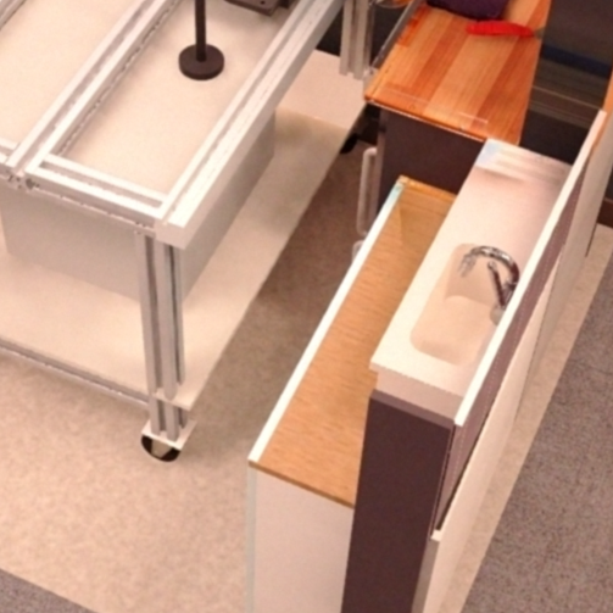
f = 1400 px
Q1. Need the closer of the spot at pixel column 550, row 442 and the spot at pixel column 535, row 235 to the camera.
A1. spot at pixel column 535, row 235

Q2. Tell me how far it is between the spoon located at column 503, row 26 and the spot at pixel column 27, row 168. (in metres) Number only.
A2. 0.64

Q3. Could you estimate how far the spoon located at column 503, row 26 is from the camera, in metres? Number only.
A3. 1.82

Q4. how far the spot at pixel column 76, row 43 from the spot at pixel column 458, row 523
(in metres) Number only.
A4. 0.80

